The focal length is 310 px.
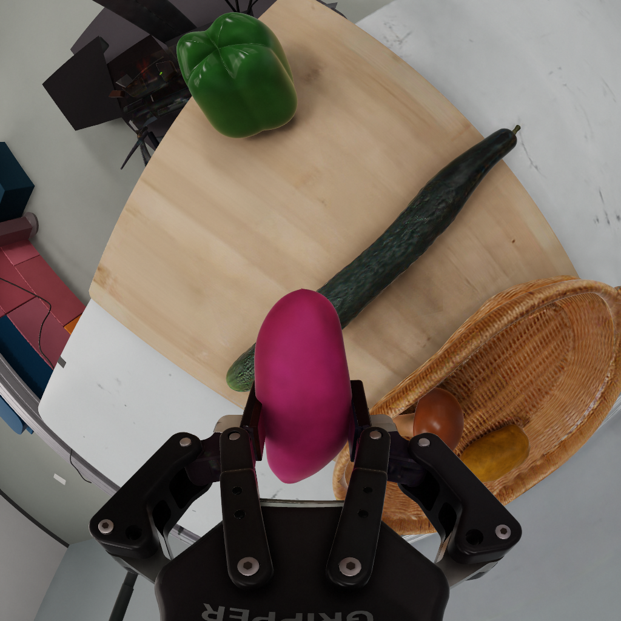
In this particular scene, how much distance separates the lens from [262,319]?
281mm

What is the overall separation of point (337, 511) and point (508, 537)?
0.055 m

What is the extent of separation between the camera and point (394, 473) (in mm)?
111

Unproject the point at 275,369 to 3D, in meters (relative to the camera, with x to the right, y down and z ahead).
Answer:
(-0.015, 0.024, 0.127)

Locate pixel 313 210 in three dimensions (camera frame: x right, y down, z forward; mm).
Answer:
(3, -80, 241)

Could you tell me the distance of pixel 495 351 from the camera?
277 millimetres

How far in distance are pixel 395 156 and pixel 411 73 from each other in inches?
2.94

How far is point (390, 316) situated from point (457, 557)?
223 millimetres

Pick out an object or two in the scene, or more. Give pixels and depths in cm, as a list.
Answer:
- dark green cucumber (440, 199): 20.2 cm
- magenta sweet potato (290, 330): 12.4 cm
- yellow brown potato (510, 441): 28.5 cm
- green bell pepper (221, 56): 13.0 cm

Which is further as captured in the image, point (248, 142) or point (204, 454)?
point (248, 142)

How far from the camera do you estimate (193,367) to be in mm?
306

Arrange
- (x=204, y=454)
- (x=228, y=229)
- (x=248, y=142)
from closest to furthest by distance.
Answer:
(x=204, y=454) → (x=248, y=142) → (x=228, y=229)

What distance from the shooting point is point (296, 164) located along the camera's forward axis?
0.742 ft

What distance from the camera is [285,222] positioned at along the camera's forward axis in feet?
0.806

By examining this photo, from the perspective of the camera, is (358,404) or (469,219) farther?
(469,219)

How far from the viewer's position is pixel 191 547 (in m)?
0.070

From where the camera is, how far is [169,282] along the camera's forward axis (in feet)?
0.883

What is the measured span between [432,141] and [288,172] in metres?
0.119
